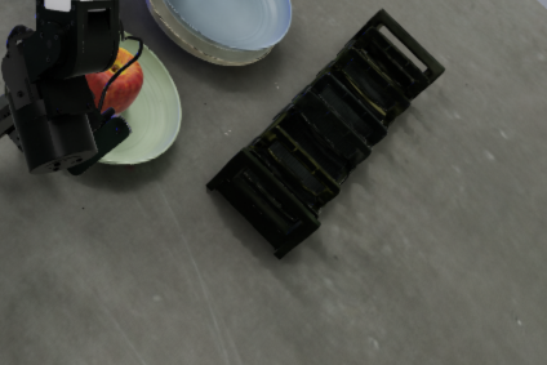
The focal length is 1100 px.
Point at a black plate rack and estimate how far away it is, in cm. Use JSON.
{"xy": [262, 174], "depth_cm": 119.5}
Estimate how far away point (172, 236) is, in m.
1.19
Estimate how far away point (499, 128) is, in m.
1.58
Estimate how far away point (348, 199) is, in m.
1.35
